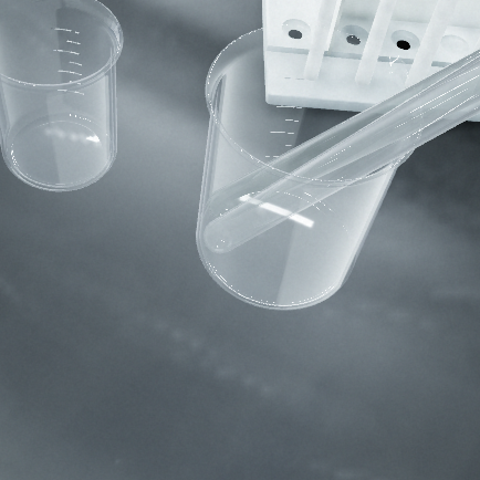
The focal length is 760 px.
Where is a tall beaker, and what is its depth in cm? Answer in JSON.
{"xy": [269, 85], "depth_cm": 30.2}
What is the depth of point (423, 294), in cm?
33.5
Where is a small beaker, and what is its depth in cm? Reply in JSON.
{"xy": [43, 31], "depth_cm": 32.2}
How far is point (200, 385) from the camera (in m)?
0.298
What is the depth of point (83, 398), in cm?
28.8
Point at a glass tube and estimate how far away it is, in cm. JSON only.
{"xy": [372, 153], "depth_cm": 24.9}
